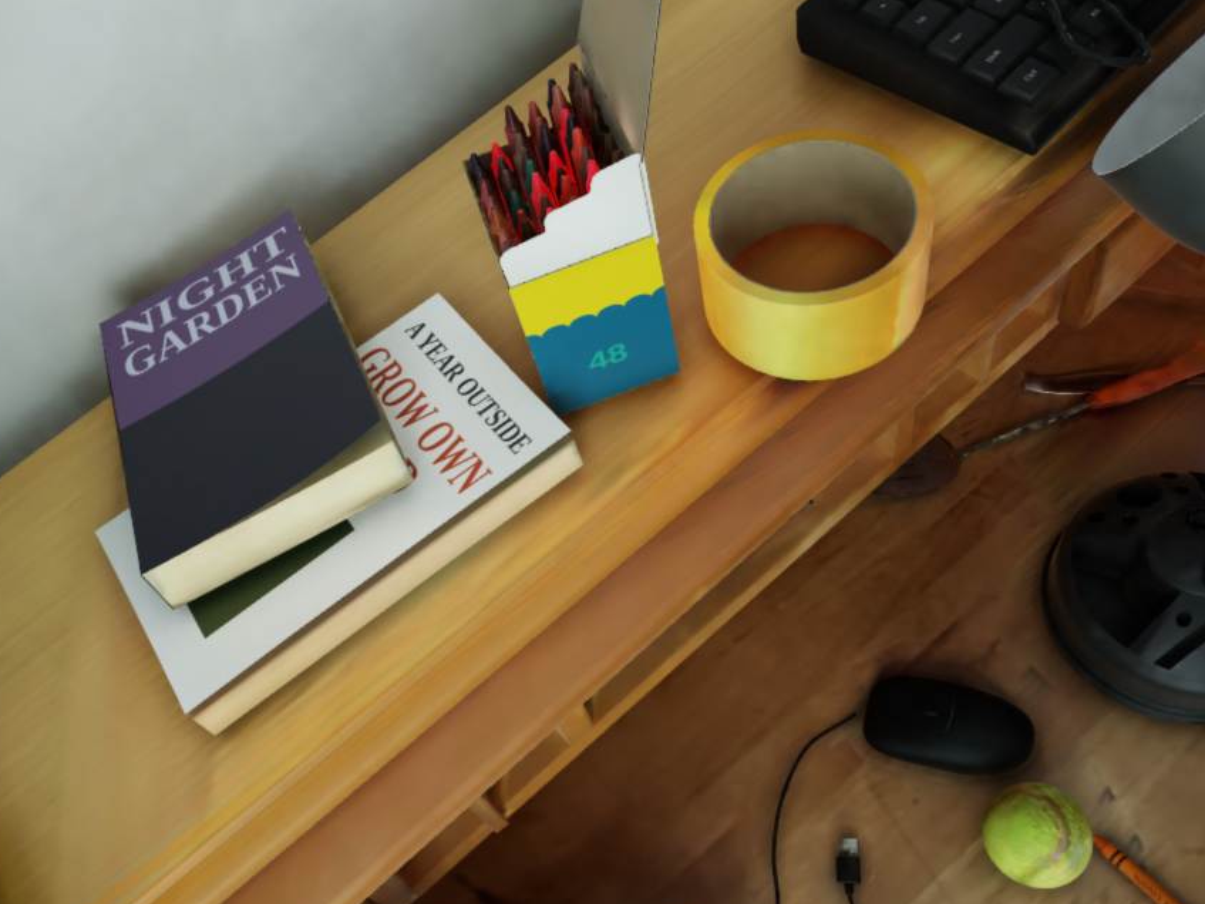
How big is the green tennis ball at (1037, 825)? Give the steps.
Real size ≈ 6.2 cm
Edges: (1037, 783), (1037, 888)
Apparent size = 888 - 783 = 105 px
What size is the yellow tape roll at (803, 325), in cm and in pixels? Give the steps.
Real size ≈ 10.2 cm
Edges: (814, 129), (814, 379)
Apparent size = 379 - 129 = 250 px
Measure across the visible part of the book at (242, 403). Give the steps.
Real size ≈ 10.9 cm
Edges: (124, 466), (354, 345)
Apparent size = sqrt((354 - 124)^2 + (466 - 345)^2) = 260 px
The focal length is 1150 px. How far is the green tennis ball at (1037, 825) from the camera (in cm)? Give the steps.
Distance = focal length * real size / apparent size = 1150 * 6.2 / 105 = 67.9 cm
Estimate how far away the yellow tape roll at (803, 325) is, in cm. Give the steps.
Distance = focal length * real size / apparent size = 1150 * 10.2 / 250 = 46.9 cm
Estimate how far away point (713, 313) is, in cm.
47.0
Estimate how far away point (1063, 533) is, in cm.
80.0
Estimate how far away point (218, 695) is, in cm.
42.7
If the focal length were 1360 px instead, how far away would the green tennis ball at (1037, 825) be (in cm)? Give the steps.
Distance = focal length * real size / apparent size = 1360 * 6.2 / 105 = 80.3 cm
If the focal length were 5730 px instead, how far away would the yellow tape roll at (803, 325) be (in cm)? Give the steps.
Distance = focal length * real size / apparent size = 5730 * 10.2 / 250 = 233.8 cm
